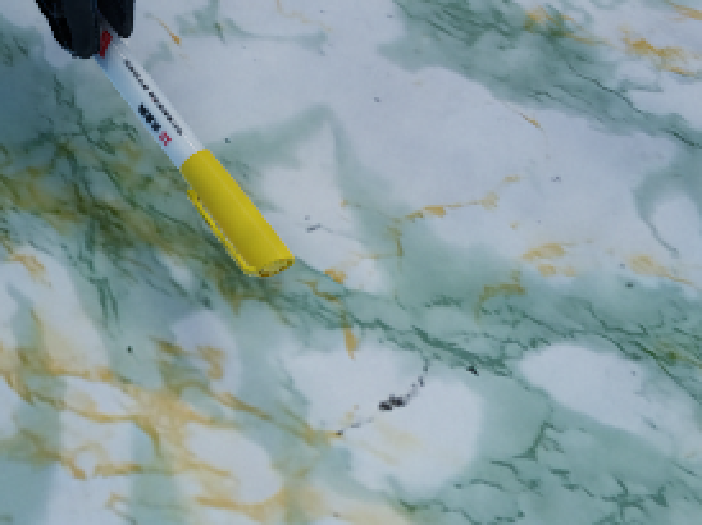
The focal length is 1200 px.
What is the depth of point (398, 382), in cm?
36.1
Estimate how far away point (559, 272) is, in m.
0.381
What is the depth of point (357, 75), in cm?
40.8
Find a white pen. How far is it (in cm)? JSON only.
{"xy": [157, 108], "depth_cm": 35.4}
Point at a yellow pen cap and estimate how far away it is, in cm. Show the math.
Pixel: (267, 257)
Edge pixels: (185, 158), (277, 273)
Apparent size = √((277 - 185)² + (273 - 158)²) = 147 px
Physical size ≈ 4.3 cm
Depth = focal length × physical size / apparent size = 1200 × 4.3 / 147 = 35.1 cm
